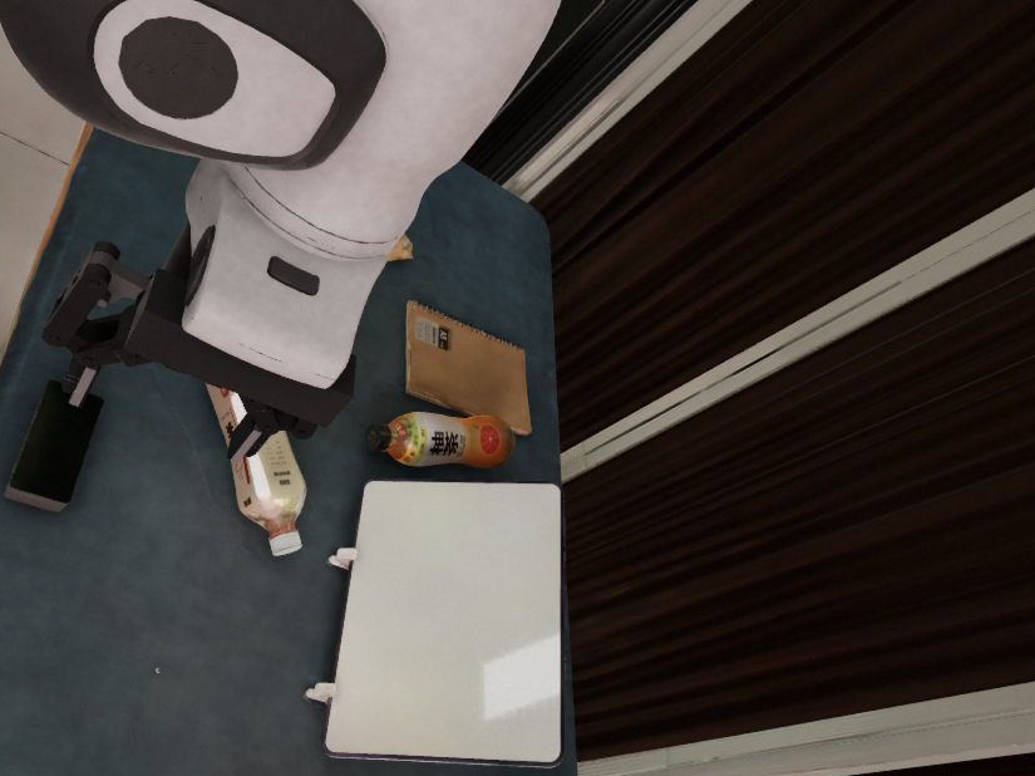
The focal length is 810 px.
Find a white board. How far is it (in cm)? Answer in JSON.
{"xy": [496, 689], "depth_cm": 77.2}
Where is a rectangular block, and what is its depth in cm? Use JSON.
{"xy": [49, 436], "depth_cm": 71.0}
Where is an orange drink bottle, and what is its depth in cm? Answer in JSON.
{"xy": [442, 440], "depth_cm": 96.5}
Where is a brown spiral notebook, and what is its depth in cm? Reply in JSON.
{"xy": [471, 357], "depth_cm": 114.1}
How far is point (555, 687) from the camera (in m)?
0.769
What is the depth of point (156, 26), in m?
0.223
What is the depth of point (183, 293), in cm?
32.3
